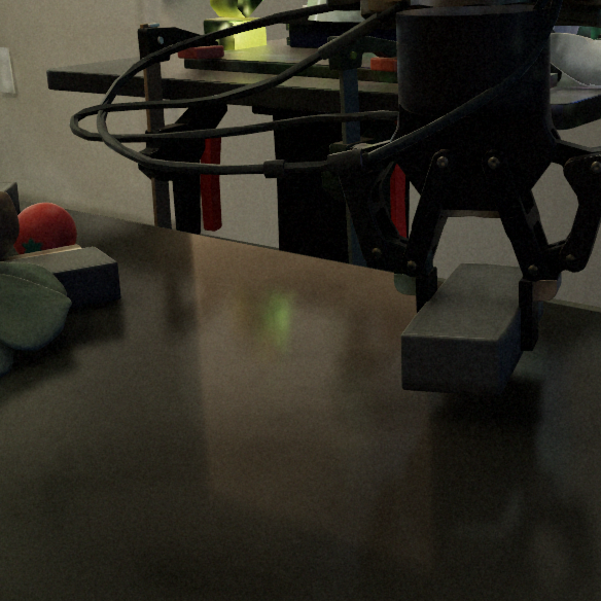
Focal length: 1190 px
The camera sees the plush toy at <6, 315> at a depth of 70.4 centimetres.
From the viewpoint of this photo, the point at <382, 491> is 51.6 centimetres away.
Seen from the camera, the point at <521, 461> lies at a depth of 53.6 centimetres.
